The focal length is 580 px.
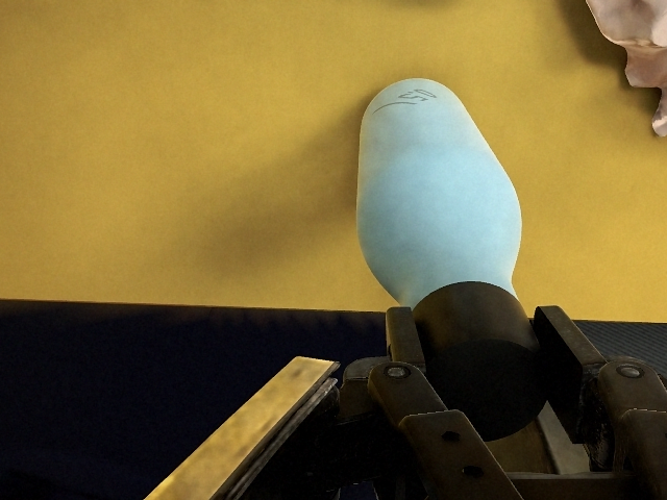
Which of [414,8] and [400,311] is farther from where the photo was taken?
[414,8]

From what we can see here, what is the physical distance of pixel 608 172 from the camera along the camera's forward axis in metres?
0.403

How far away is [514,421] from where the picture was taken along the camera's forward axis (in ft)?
0.503

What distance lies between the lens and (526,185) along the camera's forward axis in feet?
1.343

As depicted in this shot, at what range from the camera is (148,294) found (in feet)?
1.512

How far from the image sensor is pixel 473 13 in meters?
0.358

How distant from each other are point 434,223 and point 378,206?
0.031 meters

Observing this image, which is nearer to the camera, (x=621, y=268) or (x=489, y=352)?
(x=489, y=352)

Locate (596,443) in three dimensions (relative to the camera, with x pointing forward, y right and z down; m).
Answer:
(0.124, 0.058, 0.042)

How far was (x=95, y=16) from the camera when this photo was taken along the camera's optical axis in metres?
0.367

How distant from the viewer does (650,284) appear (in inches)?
17.47

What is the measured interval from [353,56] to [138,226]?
20.0cm

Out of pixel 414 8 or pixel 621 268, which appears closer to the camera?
pixel 414 8

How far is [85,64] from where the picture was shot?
381 millimetres

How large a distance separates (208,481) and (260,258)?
0.360m

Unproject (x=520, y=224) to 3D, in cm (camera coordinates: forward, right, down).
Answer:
(22.6, 7.4, -1.0)

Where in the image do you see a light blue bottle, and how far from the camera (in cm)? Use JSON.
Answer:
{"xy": [420, 244], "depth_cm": 19.4}

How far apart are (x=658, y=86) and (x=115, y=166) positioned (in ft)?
1.211
